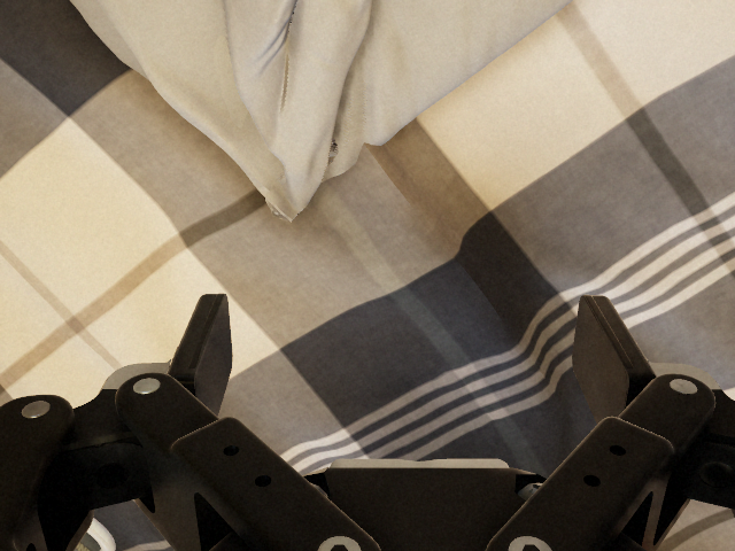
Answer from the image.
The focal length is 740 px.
distance camera to pixel (227, 39):
30.9 centimeters
depth to pixel (572, 4):
30.9 centimeters
range pixel (572, 4) to pixel (693, 150):
9.2 centimeters
closer: pixel (420, 502) or pixel (341, 87):
pixel (420, 502)
deeper of pixel (455, 442) and pixel (721, 147):
pixel (455, 442)
pixel (455, 442) / pixel (227, 39) distance:
24.7 centimeters
real distance pixel (341, 87) to pixel (721, 147):
18.1 centimeters
pixel (693, 150) distance from lens:
34.2 centimeters
